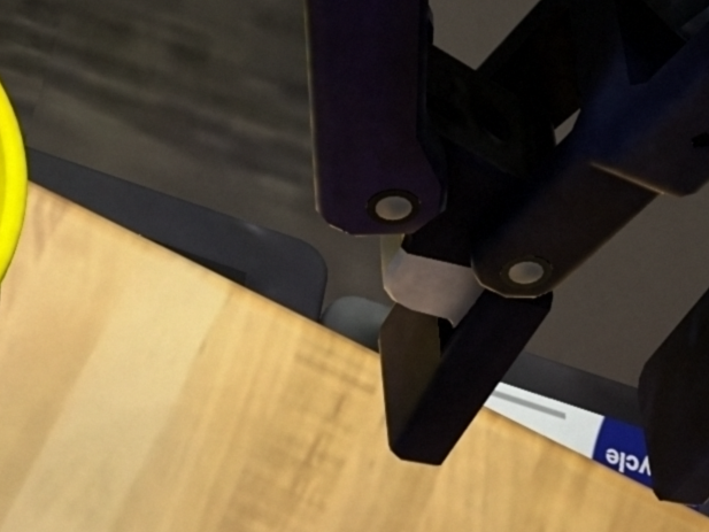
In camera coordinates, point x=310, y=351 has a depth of 61 cm.
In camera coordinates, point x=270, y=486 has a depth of 58 cm.
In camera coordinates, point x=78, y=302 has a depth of 59 cm.
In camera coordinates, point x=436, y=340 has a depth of 25 cm.
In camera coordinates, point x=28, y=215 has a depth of 60 cm.
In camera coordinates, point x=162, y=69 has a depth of 189 cm.
